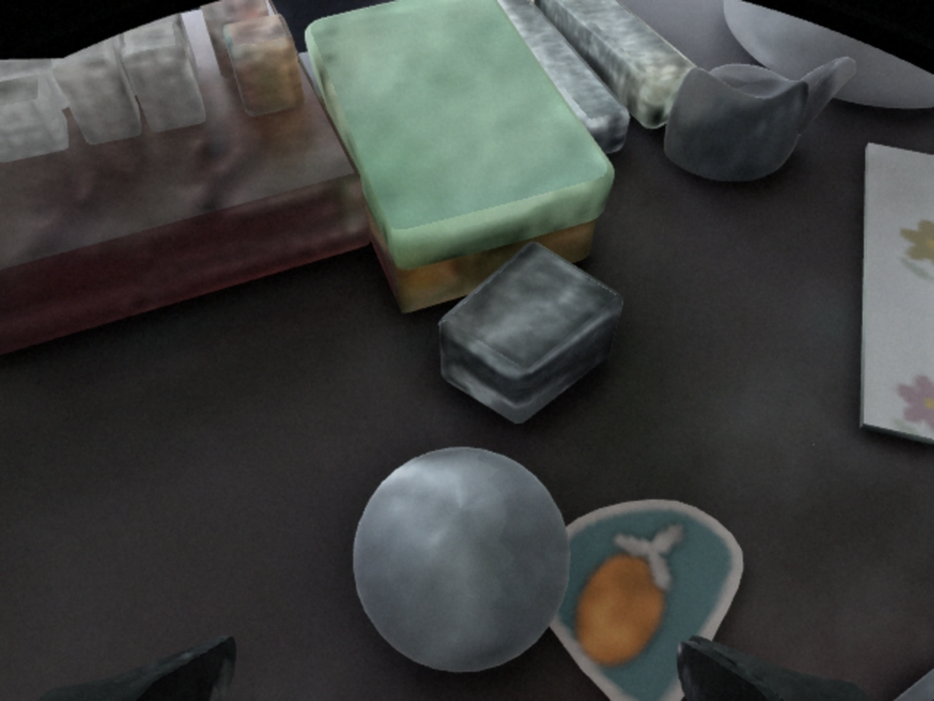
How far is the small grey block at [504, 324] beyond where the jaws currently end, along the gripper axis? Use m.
approx. 0.107 metres

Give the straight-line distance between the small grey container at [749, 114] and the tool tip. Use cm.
approx. 25.1 centimetres

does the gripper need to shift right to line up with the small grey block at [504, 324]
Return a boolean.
true

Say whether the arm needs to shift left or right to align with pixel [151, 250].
left

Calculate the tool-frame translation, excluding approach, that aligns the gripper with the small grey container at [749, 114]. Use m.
0.114 metres to the right, then 0.146 metres up

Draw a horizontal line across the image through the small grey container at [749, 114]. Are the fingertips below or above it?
below

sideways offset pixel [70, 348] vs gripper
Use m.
0.142 metres to the left

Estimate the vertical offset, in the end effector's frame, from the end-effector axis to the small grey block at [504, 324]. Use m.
0.060 metres up

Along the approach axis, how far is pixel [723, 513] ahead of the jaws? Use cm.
approx. 10.5 centimetres

